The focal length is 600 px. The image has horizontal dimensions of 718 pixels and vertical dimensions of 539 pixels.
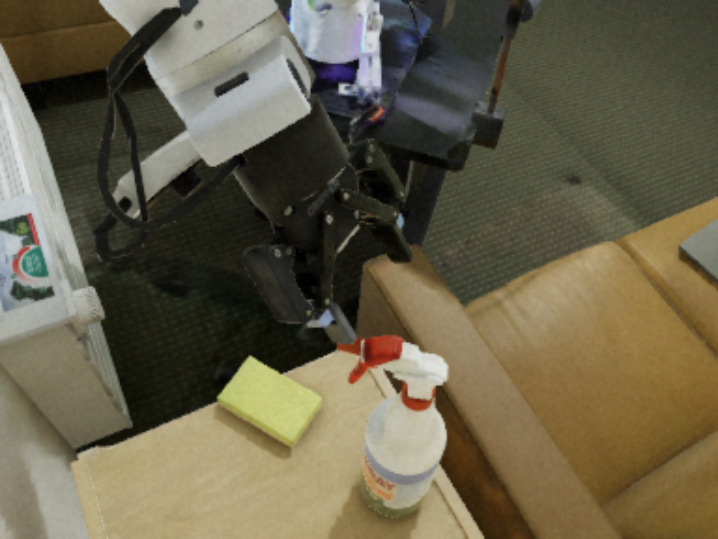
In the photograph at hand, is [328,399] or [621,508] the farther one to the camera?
[621,508]

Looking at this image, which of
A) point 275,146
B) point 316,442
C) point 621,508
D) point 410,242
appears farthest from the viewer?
point 410,242

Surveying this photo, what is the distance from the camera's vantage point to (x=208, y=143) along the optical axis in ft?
1.03

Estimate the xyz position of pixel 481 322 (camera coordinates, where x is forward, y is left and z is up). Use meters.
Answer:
(1.207, -0.251, -0.109)

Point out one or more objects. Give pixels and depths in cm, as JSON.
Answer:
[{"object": "yellow sponge", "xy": [298, 407], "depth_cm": 76.7}, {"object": "white spray bottle", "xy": [387, 457], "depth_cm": 59.2}]

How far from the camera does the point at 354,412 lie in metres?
0.79

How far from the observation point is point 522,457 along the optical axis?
0.81m

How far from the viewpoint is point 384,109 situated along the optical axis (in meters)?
1.15

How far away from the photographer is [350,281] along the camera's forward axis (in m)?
1.82

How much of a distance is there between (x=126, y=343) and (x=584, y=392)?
46.27 inches

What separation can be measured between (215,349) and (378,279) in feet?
2.69

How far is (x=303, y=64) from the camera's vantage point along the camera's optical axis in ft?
1.20

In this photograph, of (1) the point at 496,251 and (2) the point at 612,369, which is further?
(1) the point at 496,251

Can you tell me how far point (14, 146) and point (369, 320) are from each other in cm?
78.8

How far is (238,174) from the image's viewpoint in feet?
1.29

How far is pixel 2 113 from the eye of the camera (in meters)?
1.29

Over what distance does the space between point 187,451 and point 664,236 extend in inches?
47.05

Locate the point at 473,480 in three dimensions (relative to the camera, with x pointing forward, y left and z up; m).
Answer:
(0.868, -0.169, -0.309)
